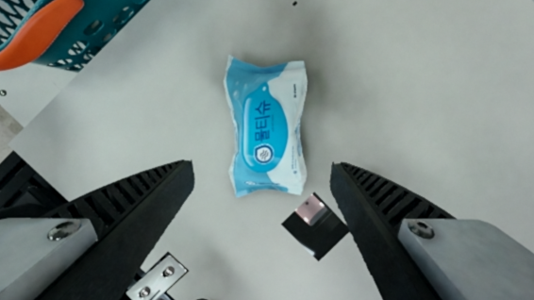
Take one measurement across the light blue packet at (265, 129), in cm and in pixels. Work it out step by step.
Physical span ≈ 13.6 cm
Edge pixels: (265, 68), (265, 189)
Span in pixels = 189 - 68 = 121 px
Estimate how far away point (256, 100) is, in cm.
16.6
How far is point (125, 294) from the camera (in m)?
0.255
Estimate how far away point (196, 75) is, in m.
0.220
